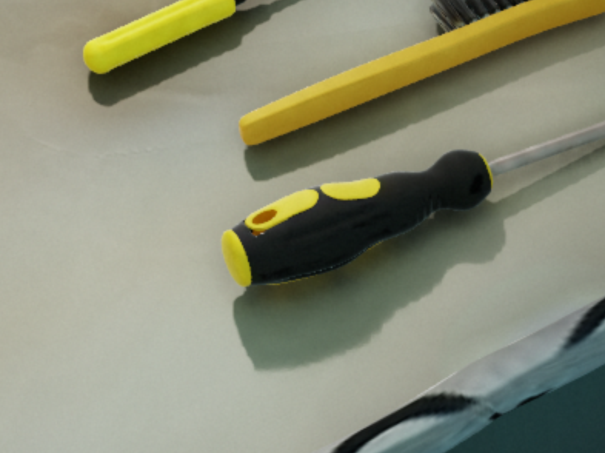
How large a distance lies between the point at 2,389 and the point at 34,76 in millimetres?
155

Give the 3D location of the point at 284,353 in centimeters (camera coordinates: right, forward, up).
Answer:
(-0.7, 93.6, -4.9)

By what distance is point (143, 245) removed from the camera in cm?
96.9

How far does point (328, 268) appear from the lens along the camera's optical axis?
94.6cm

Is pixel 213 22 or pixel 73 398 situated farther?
pixel 213 22

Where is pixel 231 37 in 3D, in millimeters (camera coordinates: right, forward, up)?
(-30, 1035, 80)

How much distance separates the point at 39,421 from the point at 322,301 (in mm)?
120

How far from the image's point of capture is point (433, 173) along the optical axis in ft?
3.143

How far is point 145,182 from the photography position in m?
0.988

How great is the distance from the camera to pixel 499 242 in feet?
3.157

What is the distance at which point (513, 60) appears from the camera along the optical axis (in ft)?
3.348

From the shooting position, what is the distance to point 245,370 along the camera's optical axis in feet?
3.058

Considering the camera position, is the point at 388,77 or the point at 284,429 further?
the point at 388,77

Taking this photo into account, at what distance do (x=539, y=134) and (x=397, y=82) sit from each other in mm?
63

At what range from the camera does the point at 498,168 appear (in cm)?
96.8

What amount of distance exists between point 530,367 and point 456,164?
89 millimetres
